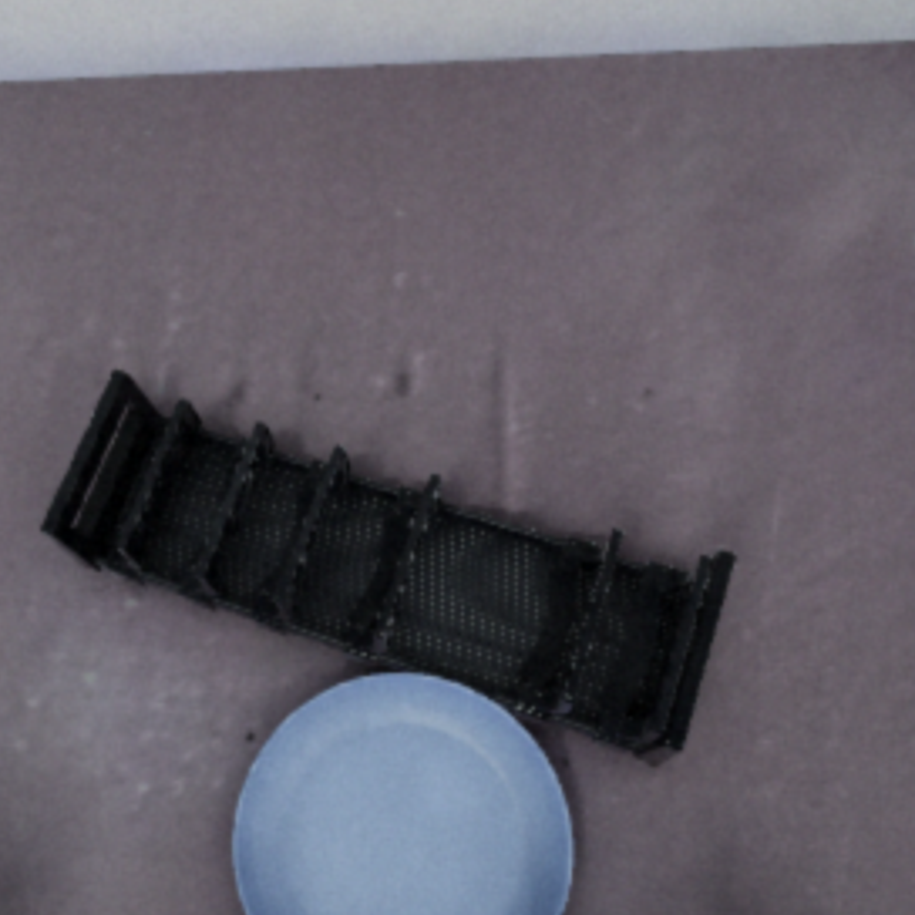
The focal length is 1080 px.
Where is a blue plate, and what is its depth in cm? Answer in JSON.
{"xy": [462, 869], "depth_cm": 64.1}
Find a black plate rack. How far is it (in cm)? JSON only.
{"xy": [593, 654], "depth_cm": 66.7}
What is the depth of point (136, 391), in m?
0.71
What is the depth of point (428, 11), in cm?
82.8
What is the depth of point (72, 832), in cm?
68.1
